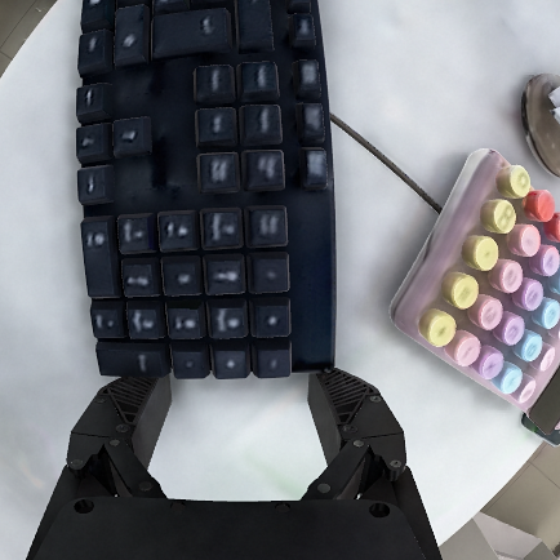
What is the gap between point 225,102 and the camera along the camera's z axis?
146 millimetres

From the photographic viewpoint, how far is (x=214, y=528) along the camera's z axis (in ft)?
0.215

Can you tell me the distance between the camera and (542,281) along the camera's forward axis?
168mm

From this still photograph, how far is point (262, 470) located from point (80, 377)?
0.403ft

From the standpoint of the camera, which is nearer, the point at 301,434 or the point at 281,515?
the point at 281,515

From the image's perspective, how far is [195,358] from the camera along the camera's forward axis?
0.159 meters

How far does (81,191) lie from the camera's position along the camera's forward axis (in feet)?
0.470

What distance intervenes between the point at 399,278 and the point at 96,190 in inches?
6.18

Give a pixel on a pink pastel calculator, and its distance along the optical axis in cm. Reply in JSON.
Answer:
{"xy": [490, 288], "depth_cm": 16.6}

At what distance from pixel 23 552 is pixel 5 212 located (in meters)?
0.311

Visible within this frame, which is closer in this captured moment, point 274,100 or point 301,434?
point 274,100

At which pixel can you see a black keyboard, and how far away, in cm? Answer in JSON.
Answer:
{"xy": [250, 128], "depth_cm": 14.1}

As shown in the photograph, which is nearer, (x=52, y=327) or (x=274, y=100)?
(x=274, y=100)

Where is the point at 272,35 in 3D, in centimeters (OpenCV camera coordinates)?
(-0.1, -11.1, 14.0)

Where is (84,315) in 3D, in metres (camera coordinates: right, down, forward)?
(-0.105, 0.020, 0.177)

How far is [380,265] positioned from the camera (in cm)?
18.7

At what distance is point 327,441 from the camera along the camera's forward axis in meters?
0.144

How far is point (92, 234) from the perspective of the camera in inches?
5.80

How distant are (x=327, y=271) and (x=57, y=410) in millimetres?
180
